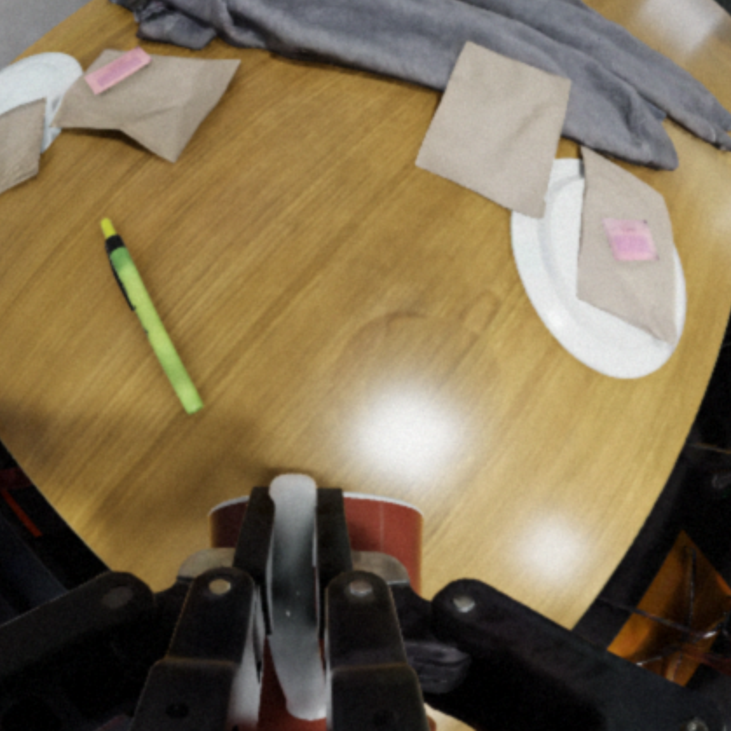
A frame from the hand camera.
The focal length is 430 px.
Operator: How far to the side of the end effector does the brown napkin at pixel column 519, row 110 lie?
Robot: Best guess: 17.4 cm to the right.
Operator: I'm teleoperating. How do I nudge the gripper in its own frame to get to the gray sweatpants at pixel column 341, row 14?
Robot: You'd move 2.9 cm to the right, 29.1 cm up and 24.3 cm forward.
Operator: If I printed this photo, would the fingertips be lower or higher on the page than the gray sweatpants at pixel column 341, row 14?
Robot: The fingertips are lower in the photo.
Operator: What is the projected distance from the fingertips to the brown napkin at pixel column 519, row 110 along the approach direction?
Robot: 22.2 cm or so.
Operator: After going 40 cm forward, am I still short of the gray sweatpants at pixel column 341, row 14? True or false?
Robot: False.
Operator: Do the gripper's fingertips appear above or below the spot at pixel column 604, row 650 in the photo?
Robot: The gripper's fingertips appear above the spot at pixel column 604, row 650 in the photo.
